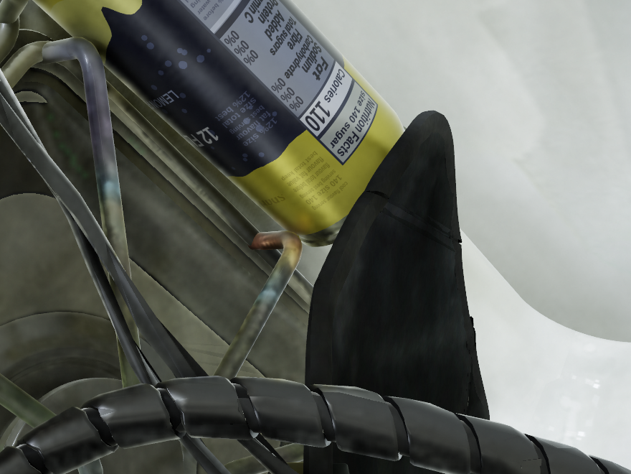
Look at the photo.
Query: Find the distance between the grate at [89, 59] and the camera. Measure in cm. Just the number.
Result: 27.2
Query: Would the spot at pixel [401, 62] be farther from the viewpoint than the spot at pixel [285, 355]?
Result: Yes
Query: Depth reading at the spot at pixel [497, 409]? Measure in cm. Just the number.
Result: 42.3
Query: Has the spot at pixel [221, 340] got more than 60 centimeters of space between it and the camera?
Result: No
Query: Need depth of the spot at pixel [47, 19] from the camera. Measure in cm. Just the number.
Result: 30.5
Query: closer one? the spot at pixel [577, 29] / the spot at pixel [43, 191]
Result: spot at pixel [43, 191]
